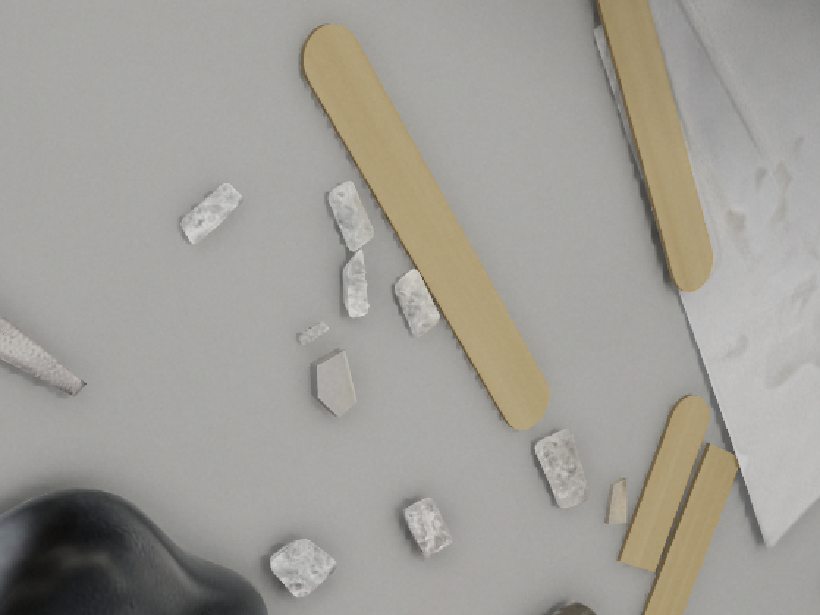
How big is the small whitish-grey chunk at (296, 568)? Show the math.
True span ≈ 1.5 cm
Edges: (282, 582), (319, 548)
Span in pixels = √((319 − 282)² + (582 − 548)²) = 50 px
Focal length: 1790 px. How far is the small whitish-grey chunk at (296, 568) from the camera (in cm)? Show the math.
Distance = focal length × true span ÷ span in pixels = 1790 × 1.5 ÷ 50 = 53.7 cm
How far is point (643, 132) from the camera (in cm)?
56.5
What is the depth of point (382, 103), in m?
0.502
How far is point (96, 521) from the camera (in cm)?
44.3
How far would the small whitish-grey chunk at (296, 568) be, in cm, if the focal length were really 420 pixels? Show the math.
Distance = focal length × true span ÷ span in pixels = 420 × 1.5 ÷ 50 = 12.6 cm
